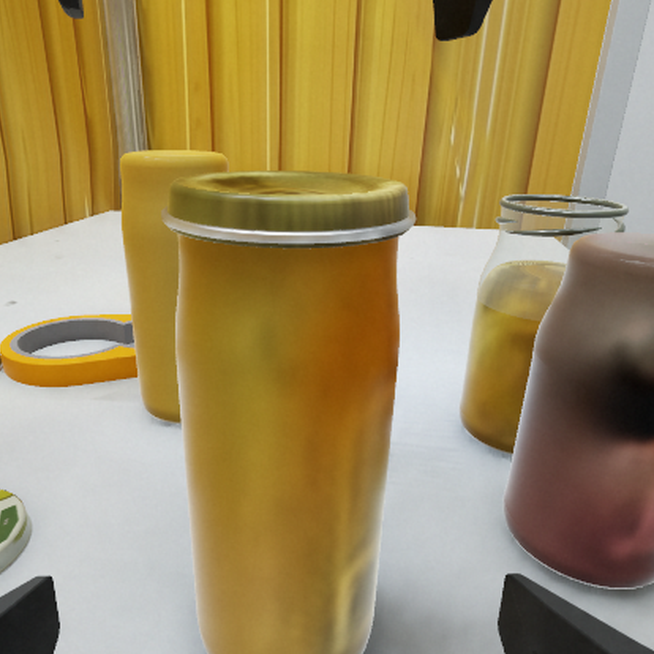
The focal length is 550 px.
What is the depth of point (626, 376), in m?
0.167
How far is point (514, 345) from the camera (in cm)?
25.5
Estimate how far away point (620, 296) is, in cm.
16.6
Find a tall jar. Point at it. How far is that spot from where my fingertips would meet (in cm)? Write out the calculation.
Where the fingertips would meet: pixel (281, 599), depth: about 11.1 cm
Tall jar: pixel (263, 389), depth: about 11.7 cm
Forward = object depth - fingertip depth = 11.7 - 11.1 = 0.6 cm
Right of the fingertips: about -0.4 cm
Down from the fingertips: about -4.2 cm
Total distance = sqrt(forward^2 + right^2 + down^2) = sqrt(0.6^2 + (-0.4)^2 + (-4.2)^2) = 4.3 cm
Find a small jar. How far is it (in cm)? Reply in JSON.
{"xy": [634, 430], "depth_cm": 17.2}
